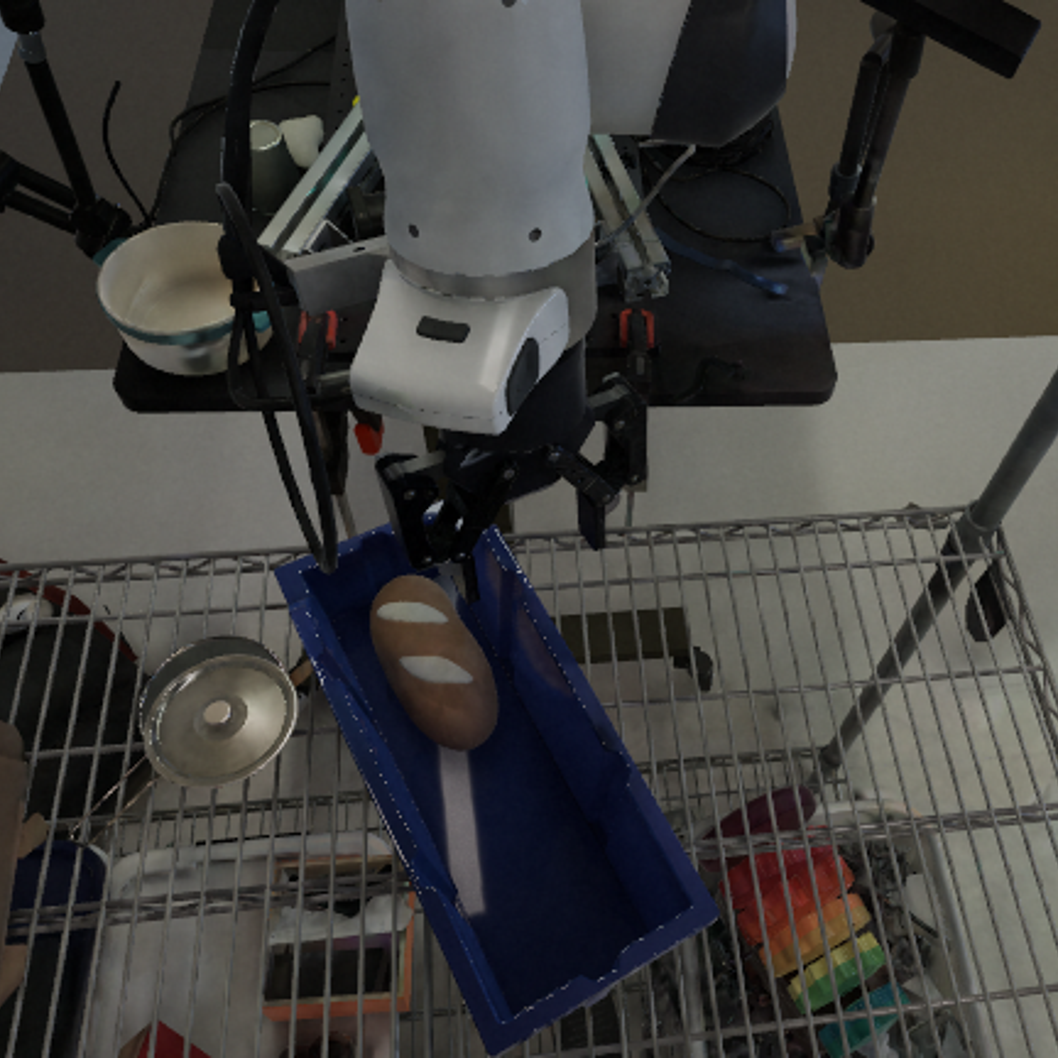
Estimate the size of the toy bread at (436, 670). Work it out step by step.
Physical size ≈ 13.4 cm
Opposite edges: (386, 585), (481, 744)
Size in the image = √((481 − 386)² + (744 − 585)²) = 185 px
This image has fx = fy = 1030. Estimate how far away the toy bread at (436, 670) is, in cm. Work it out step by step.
Distance from the camera = focal length × physical size ÷ size in the image = 1030 × 13.4 ÷ 185 = 74.6 cm
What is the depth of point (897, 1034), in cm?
118.9
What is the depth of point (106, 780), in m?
1.314
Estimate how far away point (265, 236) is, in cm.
85.9
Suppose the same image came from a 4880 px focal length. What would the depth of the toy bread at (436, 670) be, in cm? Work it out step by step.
Distance from the camera = focal length × physical size ÷ size in the image = 4880 × 13.4 ÷ 185 = 353.5 cm
